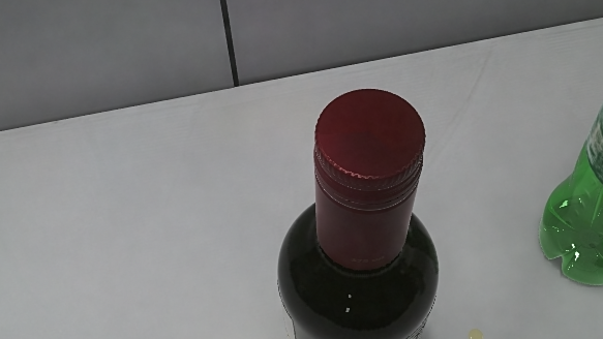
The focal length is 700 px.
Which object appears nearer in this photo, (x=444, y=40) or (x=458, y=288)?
(x=458, y=288)

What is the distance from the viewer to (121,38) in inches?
16.87

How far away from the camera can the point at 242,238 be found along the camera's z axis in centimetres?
43.1

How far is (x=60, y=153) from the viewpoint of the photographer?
1.535 feet

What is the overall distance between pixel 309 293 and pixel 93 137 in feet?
0.915

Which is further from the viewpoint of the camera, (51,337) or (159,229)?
(159,229)

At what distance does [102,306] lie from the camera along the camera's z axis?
1.352ft

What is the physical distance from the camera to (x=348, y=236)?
20.8cm

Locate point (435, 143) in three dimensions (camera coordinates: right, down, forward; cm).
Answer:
(8.9, -1.7, 46.2)

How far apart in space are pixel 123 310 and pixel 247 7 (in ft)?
0.644

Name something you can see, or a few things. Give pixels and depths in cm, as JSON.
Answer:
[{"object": "wine bottle", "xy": [339, 322], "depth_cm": 24.1}]

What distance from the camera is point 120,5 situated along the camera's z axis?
406 mm

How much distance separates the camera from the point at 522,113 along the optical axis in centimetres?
47.1

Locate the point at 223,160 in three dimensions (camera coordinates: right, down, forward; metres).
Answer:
(-0.051, -0.006, 0.461)

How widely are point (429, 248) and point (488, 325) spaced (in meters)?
0.169

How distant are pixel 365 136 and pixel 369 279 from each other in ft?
0.220

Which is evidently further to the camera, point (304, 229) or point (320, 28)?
point (320, 28)

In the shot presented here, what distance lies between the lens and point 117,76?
1.499 feet
